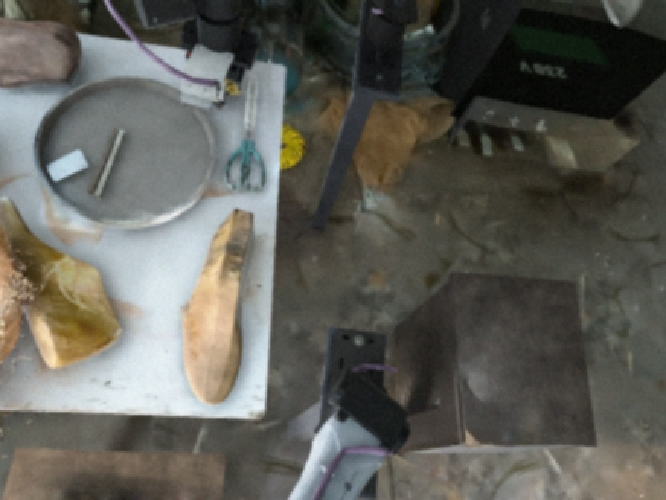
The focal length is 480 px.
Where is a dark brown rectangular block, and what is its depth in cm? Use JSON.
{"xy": [489, 389], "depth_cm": 94.1}
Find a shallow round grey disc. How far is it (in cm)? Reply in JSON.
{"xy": [154, 191], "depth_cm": 67.1}
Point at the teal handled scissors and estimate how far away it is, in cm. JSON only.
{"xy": [244, 179], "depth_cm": 70.3}
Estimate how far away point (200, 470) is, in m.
0.799
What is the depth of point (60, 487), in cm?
75.7
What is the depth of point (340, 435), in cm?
44.2
